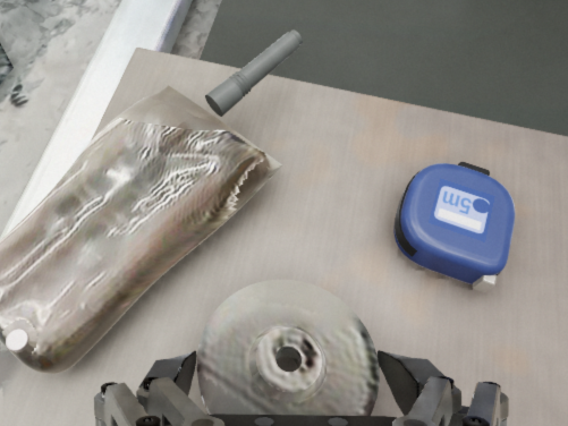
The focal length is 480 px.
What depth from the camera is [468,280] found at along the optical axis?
27.3 centimetres

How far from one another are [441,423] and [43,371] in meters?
0.17

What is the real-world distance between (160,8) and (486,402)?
60.1 cm

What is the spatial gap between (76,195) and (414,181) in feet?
0.60

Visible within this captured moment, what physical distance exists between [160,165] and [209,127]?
0.128 feet

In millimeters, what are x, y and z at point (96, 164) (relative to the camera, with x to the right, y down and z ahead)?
(-97, -25, 239)

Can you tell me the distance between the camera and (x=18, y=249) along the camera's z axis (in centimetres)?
21.8

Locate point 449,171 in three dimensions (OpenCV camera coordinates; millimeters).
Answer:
(92, -23, 281)

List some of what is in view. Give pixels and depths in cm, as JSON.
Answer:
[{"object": "blue tape measure", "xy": [469, 244], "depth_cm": 26.2}]

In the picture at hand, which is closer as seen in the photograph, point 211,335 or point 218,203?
point 211,335

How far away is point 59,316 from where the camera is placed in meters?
0.21

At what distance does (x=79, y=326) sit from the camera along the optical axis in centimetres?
21.1

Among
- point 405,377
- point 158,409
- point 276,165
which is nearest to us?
point 158,409

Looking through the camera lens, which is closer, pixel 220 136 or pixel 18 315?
pixel 18 315

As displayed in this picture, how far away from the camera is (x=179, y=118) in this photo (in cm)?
25.8

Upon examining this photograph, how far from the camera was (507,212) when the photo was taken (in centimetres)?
27.3

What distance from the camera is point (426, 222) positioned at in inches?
10.44

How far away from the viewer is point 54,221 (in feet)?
0.74
